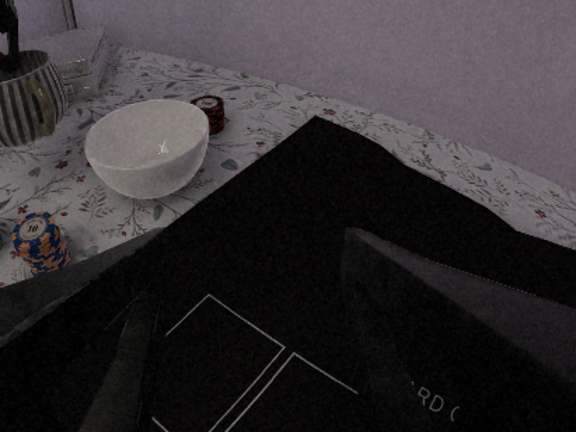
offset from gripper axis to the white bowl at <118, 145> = Left: 148 millimetres; down: 72 millimetres
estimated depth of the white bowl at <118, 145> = 387 millimetres
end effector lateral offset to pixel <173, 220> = Left: 77 millimetres
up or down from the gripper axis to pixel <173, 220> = Down
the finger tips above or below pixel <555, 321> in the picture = Above
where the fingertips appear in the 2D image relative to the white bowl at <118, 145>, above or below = Below
